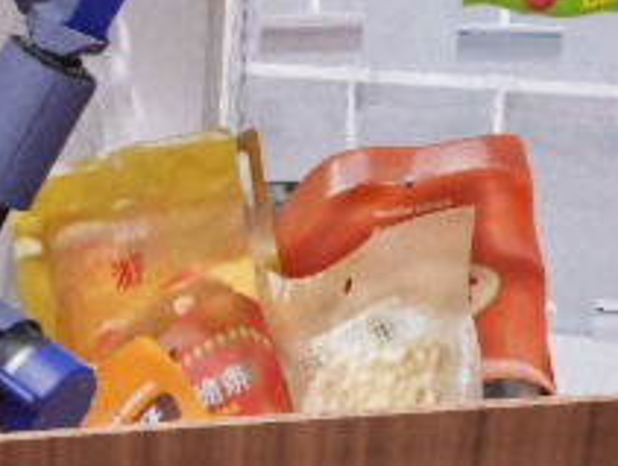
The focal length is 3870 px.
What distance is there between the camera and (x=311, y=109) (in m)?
3.413

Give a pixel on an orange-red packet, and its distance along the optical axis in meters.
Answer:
[364, 177], 2.738 meters

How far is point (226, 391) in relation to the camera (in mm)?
2736

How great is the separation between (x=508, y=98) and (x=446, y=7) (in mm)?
95

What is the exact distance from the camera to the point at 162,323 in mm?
2737

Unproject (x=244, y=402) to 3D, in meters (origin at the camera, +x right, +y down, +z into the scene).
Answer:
(-0.046, 0.120, 2.739)

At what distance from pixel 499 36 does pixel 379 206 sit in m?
0.234

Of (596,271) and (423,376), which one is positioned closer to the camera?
(423,376)

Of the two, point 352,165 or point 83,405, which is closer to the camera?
point 83,405

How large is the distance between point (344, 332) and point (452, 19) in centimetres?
63.2

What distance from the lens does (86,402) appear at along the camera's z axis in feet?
7.866

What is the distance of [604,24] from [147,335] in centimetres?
73.2

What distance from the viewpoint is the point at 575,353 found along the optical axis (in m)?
3.557

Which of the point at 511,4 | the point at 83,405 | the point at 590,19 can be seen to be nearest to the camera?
the point at 83,405

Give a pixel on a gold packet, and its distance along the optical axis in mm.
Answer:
[250, 171], 2746 mm

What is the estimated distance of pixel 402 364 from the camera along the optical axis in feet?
9.033

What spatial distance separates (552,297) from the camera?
3.559m

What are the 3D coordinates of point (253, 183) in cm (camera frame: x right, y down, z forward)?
(-4.0, -3.5, 274.9)

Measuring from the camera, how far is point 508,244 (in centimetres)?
277.7
